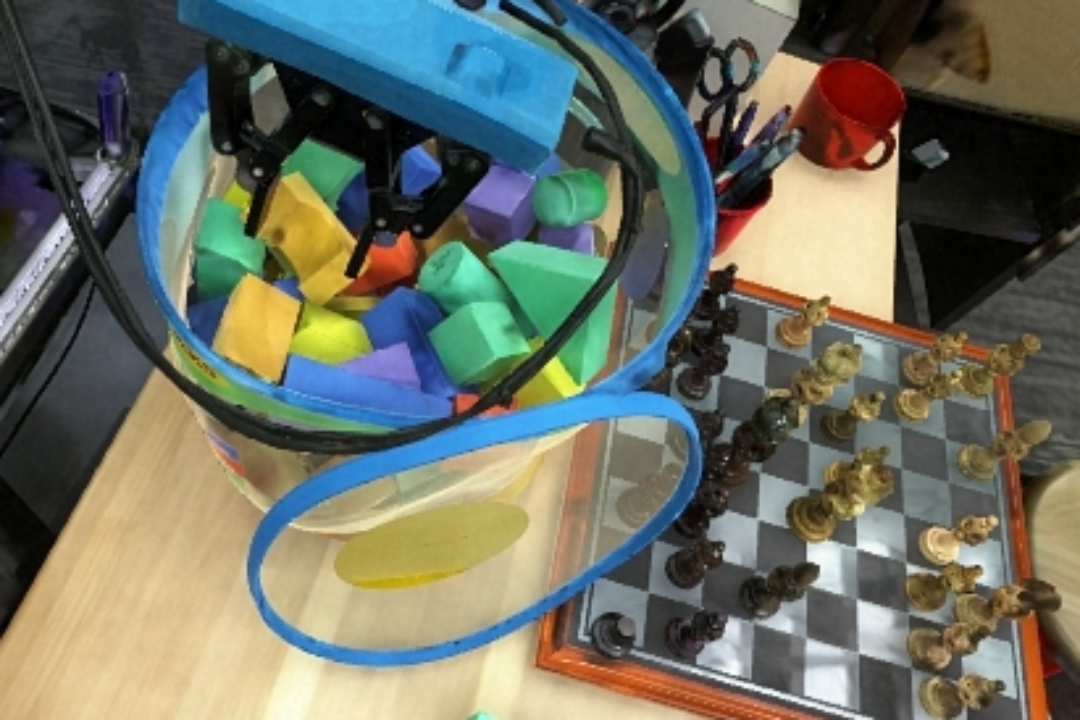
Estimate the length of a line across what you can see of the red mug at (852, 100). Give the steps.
Actual size ≈ 11.1 cm
Edge pixels: (830, 168), (865, 63)
Size in the image = √((865 − 830)² + (168 − 63)²) = 111 px
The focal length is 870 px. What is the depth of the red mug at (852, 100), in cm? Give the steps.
Distance = focal length × actual size / size in the image = 870 × 11.1 / 111 = 87.0 cm
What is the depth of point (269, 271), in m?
0.638
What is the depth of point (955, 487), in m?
0.714
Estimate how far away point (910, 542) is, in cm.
68.3
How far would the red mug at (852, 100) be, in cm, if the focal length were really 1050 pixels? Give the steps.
Distance = focal length × actual size / size in the image = 1050 × 11.1 / 111 = 105.0 cm
